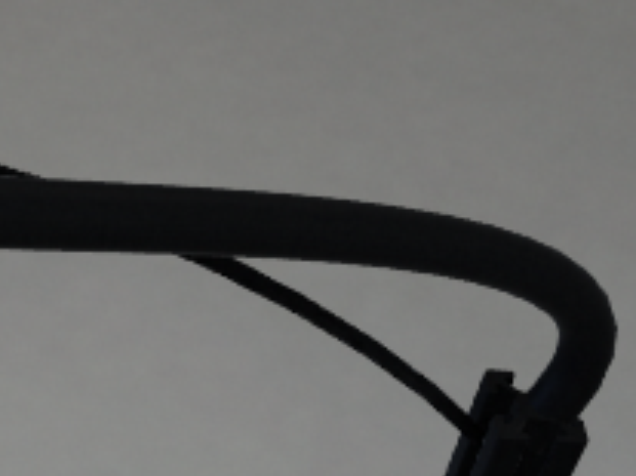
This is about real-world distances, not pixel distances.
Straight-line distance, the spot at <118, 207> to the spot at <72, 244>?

1.0 centimeters

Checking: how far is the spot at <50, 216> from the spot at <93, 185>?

1.1 centimeters

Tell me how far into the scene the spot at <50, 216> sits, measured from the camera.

23.5 centimeters

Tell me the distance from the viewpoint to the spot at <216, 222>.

25.3 centimeters

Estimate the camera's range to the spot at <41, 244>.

23.7 centimeters

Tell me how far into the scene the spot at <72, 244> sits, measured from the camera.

24.0 centimeters

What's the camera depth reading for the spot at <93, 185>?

24.3 centimeters

